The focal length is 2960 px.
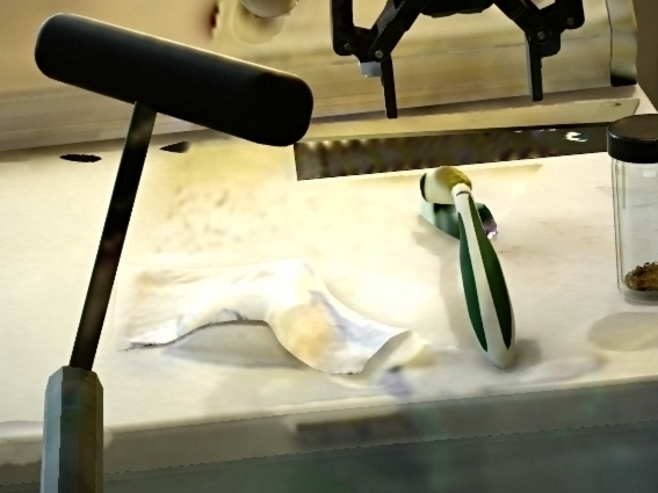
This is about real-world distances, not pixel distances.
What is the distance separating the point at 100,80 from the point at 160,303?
0.558m

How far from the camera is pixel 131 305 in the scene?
1.812m

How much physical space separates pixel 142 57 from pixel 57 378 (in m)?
0.142

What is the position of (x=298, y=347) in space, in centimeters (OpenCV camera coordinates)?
(-1.8, 5.9, 172.2)

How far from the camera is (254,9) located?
2134 millimetres

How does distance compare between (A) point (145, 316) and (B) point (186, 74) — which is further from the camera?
(A) point (145, 316)

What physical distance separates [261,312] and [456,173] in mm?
172

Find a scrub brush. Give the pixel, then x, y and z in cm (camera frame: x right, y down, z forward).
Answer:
(441,210), at (7.2, -2.3, 189.9)

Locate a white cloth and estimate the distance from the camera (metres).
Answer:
[205,294], 1.794 metres

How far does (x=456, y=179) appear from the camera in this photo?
1.861 m

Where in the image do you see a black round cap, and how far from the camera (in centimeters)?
(635, 144), 171.8 centimeters

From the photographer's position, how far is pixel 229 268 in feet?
6.030

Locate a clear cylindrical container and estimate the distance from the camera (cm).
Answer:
(641, 268), 174.7 cm

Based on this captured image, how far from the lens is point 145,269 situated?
1869 millimetres

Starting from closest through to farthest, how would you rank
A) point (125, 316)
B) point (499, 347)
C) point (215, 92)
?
point (215, 92) < point (499, 347) < point (125, 316)

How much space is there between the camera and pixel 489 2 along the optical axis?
172.6 cm

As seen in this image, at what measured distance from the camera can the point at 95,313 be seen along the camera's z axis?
1.254 m

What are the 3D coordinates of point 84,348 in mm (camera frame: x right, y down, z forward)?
(-104, 43, 1258)

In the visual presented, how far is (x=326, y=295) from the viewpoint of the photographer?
178.9 cm

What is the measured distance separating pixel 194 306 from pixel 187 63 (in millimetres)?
589

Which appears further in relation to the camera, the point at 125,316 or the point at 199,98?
the point at 125,316
